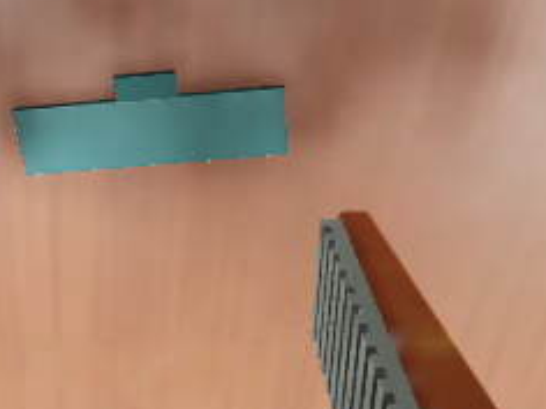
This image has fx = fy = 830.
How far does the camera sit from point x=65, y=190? 0.171 meters
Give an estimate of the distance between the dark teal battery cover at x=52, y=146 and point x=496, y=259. 0.102 meters
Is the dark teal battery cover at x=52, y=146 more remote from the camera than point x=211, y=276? no
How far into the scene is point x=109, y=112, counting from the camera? 0.159 meters
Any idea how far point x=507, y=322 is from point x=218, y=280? 0.071 meters
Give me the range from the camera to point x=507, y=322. 0.206 meters
